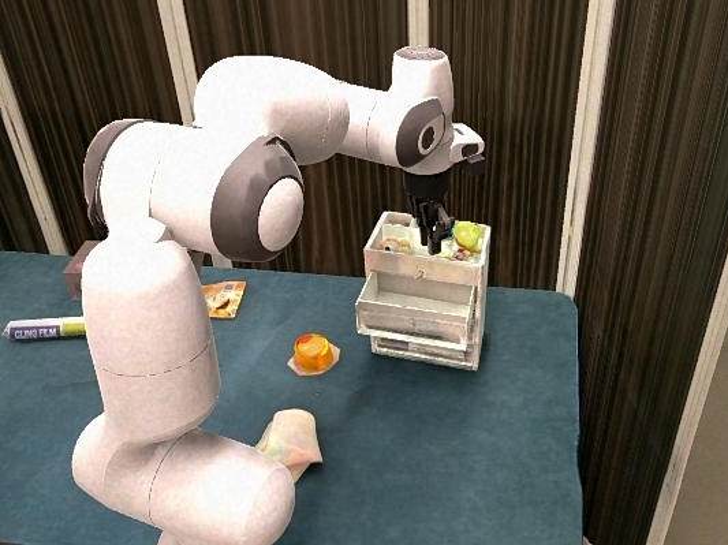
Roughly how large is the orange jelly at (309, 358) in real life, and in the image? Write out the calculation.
Real span ≈ 8.3 cm
Edges: (296, 372), (327, 340)
Apparent span = √((327 − 296)² + (372 − 340)²) = 45 px
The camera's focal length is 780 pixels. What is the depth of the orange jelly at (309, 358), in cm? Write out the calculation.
Depth = focal length × real span ÷ apparent span = 780 × 8.3 ÷ 45 = 143.9 cm
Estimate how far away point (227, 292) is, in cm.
162.5
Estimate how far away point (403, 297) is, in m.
1.425
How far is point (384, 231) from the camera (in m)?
1.426
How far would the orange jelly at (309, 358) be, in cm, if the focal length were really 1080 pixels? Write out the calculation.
Depth = focal length × real span ÷ apparent span = 1080 × 8.3 ÷ 45 = 199.2 cm
